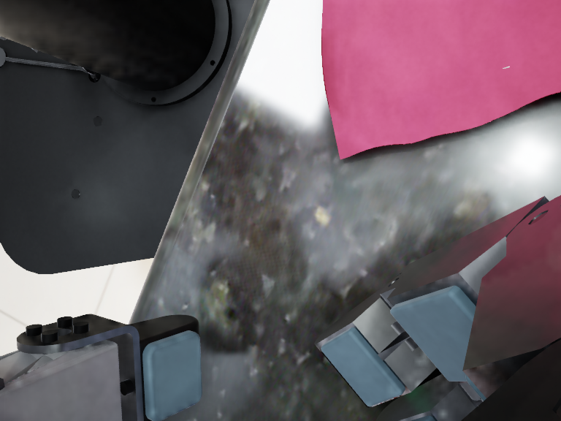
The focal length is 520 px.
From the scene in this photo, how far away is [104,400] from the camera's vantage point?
0.435 ft

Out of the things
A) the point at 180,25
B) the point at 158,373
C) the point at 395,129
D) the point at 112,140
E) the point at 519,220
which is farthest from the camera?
the point at 112,140

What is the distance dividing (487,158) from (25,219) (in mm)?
700

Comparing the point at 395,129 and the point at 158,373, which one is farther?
the point at 395,129

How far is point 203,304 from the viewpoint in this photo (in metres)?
0.18

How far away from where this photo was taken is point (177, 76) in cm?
62.2

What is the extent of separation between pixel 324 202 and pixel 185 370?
6.8 centimetres

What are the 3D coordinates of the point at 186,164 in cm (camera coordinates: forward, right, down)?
(66.0, -11.8, -5.8)

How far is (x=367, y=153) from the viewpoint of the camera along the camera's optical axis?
169 mm

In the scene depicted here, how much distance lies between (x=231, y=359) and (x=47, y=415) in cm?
7.4

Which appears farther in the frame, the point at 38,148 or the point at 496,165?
the point at 38,148

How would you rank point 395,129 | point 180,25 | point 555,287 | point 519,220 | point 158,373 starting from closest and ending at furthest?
point 555,287
point 519,220
point 158,373
point 395,129
point 180,25

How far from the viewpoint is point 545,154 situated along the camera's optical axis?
0.16 meters

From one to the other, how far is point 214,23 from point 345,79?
50.8cm

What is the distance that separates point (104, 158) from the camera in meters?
0.69

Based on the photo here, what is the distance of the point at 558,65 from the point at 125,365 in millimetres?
143

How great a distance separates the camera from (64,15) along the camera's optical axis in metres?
0.42

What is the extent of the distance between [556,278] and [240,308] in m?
0.13

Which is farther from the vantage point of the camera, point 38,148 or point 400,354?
point 38,148

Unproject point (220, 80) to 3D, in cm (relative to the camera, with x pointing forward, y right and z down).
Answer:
(64.5, -7.3, -16.0)

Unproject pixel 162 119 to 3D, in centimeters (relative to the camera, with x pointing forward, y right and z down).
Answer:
(66.7, -15.0, -11.6)

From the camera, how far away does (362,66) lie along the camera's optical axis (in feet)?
0.54

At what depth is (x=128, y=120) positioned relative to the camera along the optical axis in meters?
0.68
